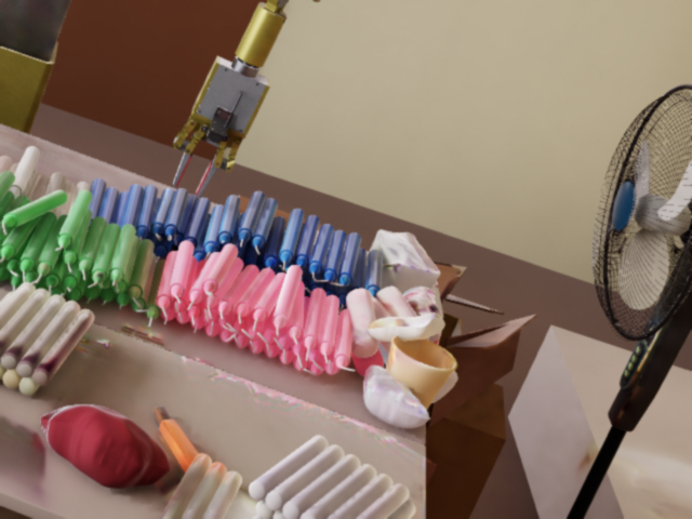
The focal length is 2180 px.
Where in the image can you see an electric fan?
[650, 265]

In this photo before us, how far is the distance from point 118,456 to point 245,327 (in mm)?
567

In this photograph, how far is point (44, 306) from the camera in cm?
295.8

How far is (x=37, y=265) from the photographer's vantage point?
3052 mm

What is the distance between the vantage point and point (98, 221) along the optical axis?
10.654 feet

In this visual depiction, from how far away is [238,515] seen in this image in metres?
2.727

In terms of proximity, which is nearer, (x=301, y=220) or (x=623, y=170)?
(x=301, y=220)

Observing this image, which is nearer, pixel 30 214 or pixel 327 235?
pixel 30 214

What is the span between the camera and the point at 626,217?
12.577 ft

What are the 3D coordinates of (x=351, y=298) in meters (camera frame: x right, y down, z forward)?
(0.009, 0.060, 3.297)

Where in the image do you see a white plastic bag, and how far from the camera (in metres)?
(408, 407), 3.115 metres

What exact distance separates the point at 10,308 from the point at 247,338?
0.407m

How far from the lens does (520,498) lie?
191.48 inches

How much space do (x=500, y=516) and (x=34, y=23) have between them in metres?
1.648

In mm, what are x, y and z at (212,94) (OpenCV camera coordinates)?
(-206, -254, 3357)

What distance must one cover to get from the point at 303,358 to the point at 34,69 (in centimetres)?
88.1

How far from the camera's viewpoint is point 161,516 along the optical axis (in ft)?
8.633

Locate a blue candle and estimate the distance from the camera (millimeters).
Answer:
(180, 208), 3437 millimeters

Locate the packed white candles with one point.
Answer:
[23, 320]

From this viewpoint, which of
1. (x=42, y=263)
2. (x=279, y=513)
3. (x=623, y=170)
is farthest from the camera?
(x=623, y=170)

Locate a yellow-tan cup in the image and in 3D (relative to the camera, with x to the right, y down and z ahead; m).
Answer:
(407, 367), at (0.088, 0.155, 3.143)

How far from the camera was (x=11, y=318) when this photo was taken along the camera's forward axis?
114.03 inches
